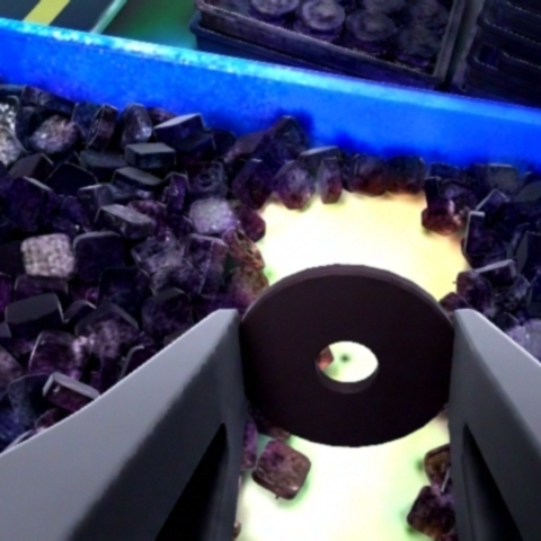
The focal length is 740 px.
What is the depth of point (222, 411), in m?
0.082
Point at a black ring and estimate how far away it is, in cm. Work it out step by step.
Location: (401, 340)
Edge pixels: (241, 355), (452, 355)
Span in pixels = 452 − 241 = 211 px
True span ≈ 2.7 cm
Distance from the camera = focal length × true span / span in pixels = 740 × 2.7 / 211 = 9.5 cm
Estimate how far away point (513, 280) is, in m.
0.357
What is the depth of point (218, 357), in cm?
7.9
